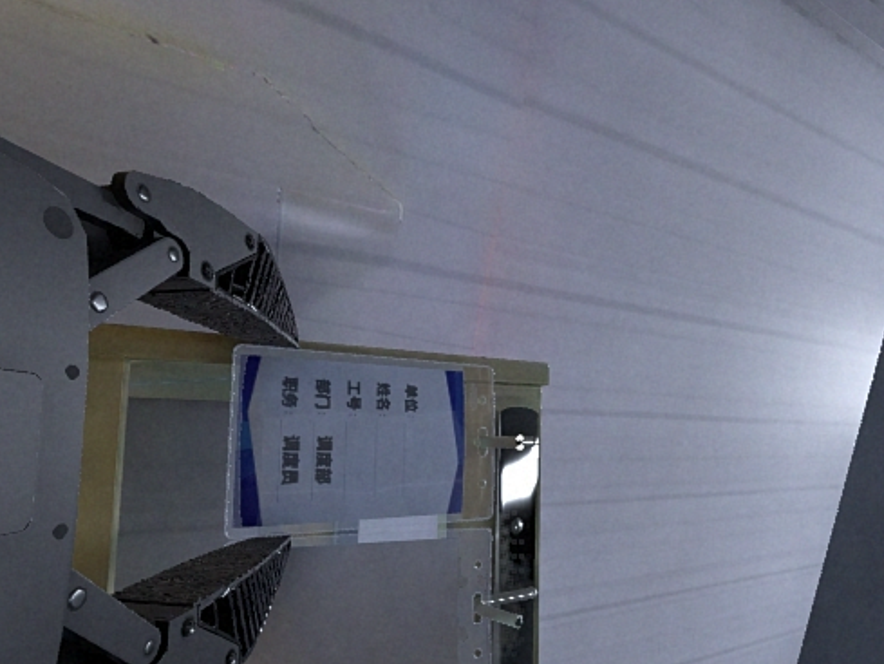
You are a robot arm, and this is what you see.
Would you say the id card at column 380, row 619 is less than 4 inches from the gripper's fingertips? yes
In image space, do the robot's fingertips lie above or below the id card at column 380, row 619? above
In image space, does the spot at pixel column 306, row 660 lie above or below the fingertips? below
